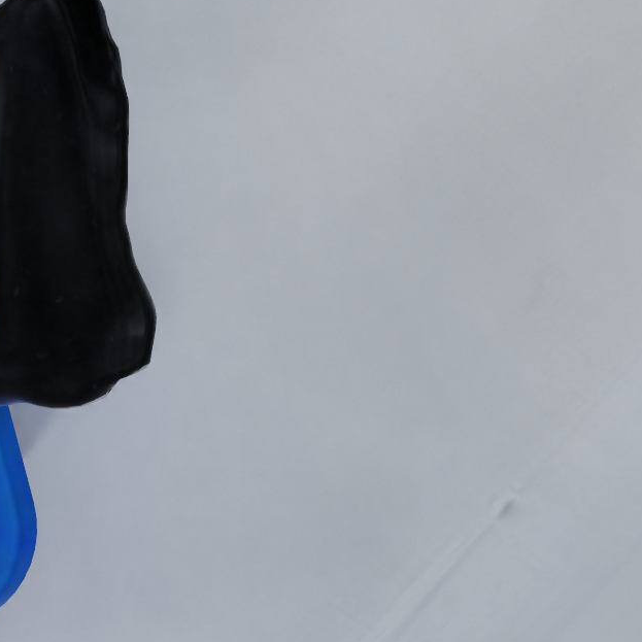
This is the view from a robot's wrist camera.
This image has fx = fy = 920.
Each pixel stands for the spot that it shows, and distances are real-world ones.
The vector from the point at x=555, y=520 to the point at x=153, y=485 has a length of 4.9 inches.
The camera is separated from the point at x=27, y=211 by 6.1 inches.
The point at x=153, y=485 has a depth from the camera of 11.5 inches.
The range from the camera to the point at x=555, y=520 is 11.5 inches.
